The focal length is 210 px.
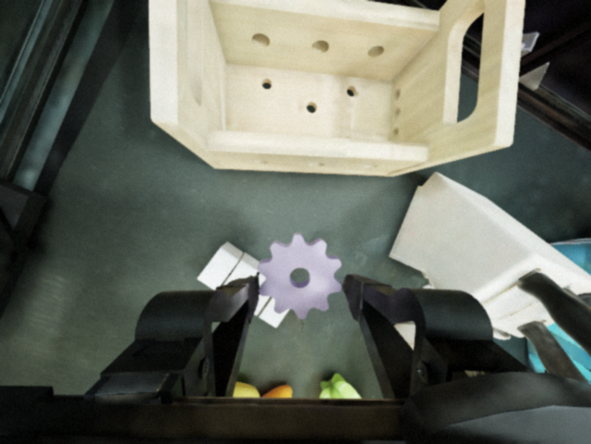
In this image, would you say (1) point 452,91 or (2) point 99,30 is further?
(2) point 99,30

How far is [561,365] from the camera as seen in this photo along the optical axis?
0.441 ft

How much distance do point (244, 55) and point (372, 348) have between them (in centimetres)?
25.6

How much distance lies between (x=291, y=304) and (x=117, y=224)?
0.207 m

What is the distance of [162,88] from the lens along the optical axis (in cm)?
10.1

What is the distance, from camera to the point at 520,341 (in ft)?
0.968

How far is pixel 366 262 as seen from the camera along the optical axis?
0.847ft

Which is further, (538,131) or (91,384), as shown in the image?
(538,131)

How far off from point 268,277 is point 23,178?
0.272 meters

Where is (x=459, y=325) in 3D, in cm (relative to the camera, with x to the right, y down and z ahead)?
(4.8, 3.0, 6.2)

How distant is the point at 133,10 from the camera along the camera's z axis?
0.689 ft

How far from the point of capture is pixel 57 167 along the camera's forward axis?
0.211 m

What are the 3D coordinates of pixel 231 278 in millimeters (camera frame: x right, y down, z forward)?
(-61, 54, 201)

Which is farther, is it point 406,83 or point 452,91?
point 406,83

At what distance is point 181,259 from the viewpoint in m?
0.230

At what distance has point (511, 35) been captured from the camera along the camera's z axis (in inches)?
4.84

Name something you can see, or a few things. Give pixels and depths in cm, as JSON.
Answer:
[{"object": "purple gear", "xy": [307, 253], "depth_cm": 13.1}, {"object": "wooden box", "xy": [306, 55], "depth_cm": 20.2}, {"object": "white toy knife block", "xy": [478, 266], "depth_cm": 15.3}]

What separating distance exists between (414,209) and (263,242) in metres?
0.177
